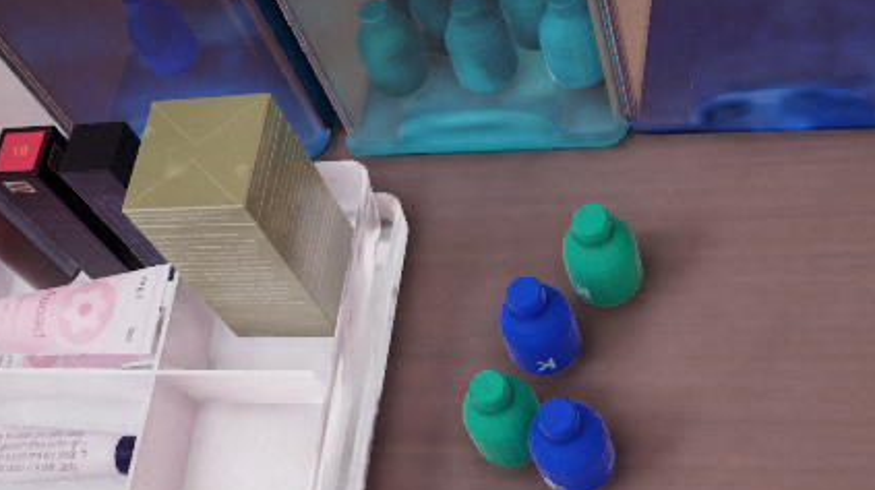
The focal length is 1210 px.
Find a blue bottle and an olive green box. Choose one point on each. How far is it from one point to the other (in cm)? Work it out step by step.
Blue bottle: pixel (592, 451), depth: about 39.3 cm
Olive green box: pixel (296, 234), depth: about 42.5 cm
Difference in the image plane: about 12.4 cm
Depth difference = 42.5 - 39.3 = 3.2 cm
Total distance = sqrt(difference in the image plane^2 + depth difference^2) = sqrt(12.4^2 + 3.2^2) = 12.8 cm
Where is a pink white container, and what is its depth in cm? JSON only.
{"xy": [46, 319], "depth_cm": 47.2}
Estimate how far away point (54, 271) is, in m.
0.506
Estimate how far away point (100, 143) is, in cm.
43.7
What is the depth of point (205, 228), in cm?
40.3
